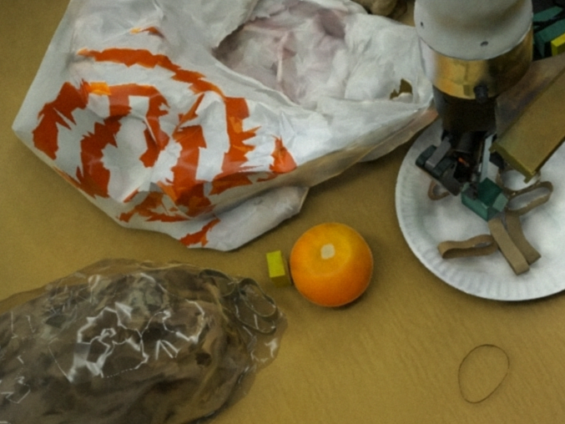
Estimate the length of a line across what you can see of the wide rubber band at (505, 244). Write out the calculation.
Physical span: about 6.0 cm
Edge pixels: (491, 219), (522, 273)
Span in pixels = sqrt((522 - 491)^2 + (273 - 219)^2) = 62 px
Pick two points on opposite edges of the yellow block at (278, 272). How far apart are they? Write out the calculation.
Physical span: about 3.5 cm
Edge pixels: (274, 251), (282, 287)
Span in pixels = sqrt((282 - 274)^2 + (287 - 251)^2) = 37 px
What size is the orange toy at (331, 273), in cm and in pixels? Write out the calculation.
Physical span: about 7.6 cm
Edge pixels: (331, 223), (331, 306)
Span in pixels = 306 - 223 = 83 px
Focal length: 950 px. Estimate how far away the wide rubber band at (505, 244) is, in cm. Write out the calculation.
Depth = focal length * physical span / span in pixels = 950 * 6.0 / 62 = 91.9 cm
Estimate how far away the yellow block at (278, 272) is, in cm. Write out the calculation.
Depth = focal length * physical span / span in pixels = 950 * 3.5 / 37 = 89.9 cm
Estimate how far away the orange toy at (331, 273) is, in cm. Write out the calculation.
Depth = focal length * physical span / span in pixels = 950 * 7.6 / 83 = 87.0 cm
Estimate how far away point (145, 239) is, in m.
0.946
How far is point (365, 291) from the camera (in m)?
0.896
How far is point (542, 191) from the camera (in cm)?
93.3
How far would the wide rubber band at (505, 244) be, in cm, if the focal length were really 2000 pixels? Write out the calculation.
Depth = focal length * physical span / span in pixels = 2000 * 6.0 / 62 = 193.5 cm
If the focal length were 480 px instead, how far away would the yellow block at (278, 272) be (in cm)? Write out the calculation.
Depth = focal length * physical span / span in pixels = 480 * 3.5 / 37 = 45.4 cm
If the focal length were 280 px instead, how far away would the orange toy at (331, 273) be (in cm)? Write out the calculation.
Depth = focal length * physical span / span in pixels = 280 * 7.6 / 83 = 25.6 cm
